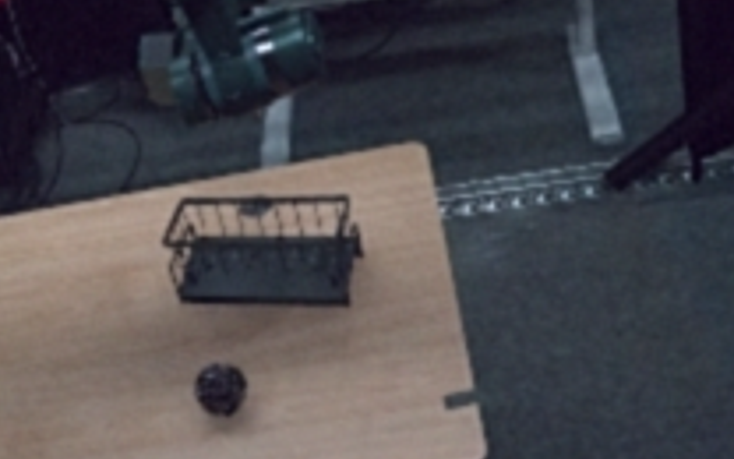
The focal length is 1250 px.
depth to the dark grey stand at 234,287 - 5.3ft
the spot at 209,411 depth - 4.7ft
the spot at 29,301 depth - 5.5ft
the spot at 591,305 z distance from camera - 8.0ft
